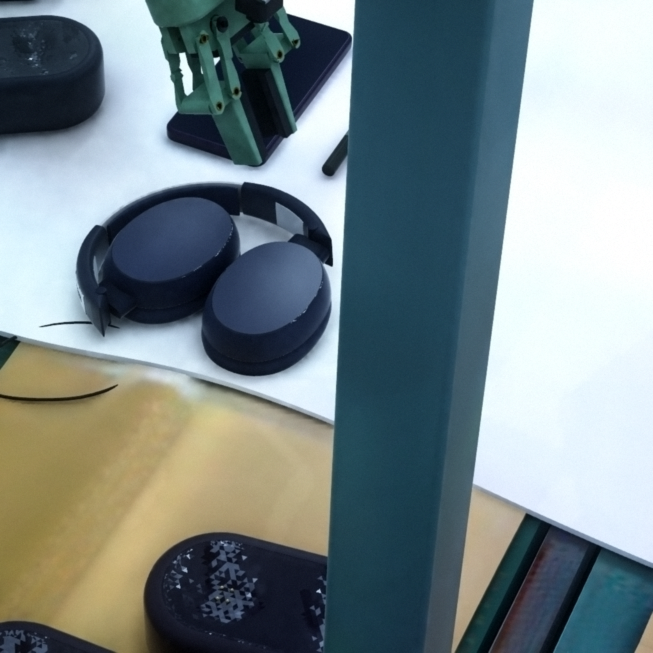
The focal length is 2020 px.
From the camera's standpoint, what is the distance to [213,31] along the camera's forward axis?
1301mm

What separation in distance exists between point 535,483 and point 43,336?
33.7 centimetres

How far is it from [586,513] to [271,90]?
35.5 cm

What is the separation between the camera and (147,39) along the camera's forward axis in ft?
5.124

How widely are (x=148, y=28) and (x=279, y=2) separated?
298 millimetres

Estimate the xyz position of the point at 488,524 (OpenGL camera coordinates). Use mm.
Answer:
(99, -121, -1237)

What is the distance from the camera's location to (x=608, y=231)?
4.673 ft

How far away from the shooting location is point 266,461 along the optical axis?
49.89 inches

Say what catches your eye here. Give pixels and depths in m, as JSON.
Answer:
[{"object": "black headphones", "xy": [174, 234], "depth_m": 1.349}]

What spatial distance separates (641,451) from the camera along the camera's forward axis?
1280 millimetres

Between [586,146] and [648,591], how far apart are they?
0.402 m

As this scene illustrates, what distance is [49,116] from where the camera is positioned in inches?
57.74

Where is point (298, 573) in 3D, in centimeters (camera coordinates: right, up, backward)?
(-1.6, -14.0, -114.9)

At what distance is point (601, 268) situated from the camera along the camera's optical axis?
1.397 meters

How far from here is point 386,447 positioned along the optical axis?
652mm

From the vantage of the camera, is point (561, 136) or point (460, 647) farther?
point (561, 136)

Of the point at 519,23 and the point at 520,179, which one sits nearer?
the point at 519,23

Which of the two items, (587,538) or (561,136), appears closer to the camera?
(587,538)
